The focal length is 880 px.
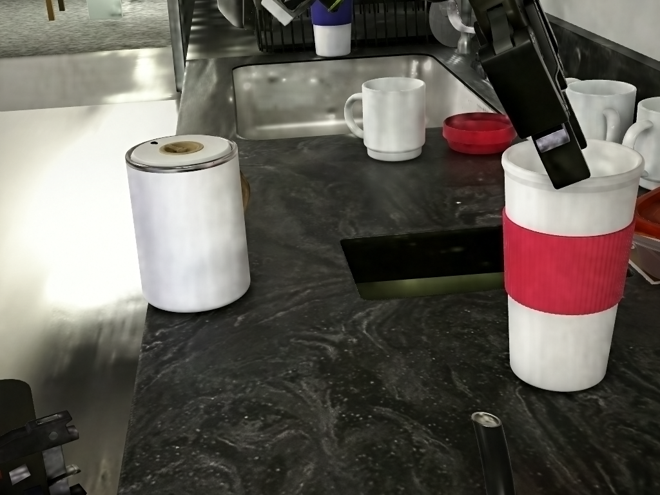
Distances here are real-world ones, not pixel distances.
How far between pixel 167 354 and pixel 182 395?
0.063 metres

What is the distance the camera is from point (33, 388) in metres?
2.262

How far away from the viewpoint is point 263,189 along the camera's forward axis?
102.1 cm

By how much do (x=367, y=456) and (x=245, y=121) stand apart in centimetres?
123.2

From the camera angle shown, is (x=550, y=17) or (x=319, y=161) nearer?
(x=319, y=161)

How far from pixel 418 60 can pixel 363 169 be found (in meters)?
0.708

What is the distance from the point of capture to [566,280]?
565mm

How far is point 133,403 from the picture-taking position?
2.031 feet

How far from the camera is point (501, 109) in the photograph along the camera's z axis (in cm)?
129.9

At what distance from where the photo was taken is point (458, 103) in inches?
59.39

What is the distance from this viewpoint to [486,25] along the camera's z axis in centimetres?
45.9

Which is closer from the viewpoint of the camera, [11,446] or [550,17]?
[11,446]

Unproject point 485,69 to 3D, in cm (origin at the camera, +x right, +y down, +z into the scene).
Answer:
(7.8, -9.0, 44.3)

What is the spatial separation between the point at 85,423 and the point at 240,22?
101.0 centimetres

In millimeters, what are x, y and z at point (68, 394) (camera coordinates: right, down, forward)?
(-663, 372, 2230)

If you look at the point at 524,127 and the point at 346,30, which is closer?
the point at 524,127

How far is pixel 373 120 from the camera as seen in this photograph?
1.077 meters
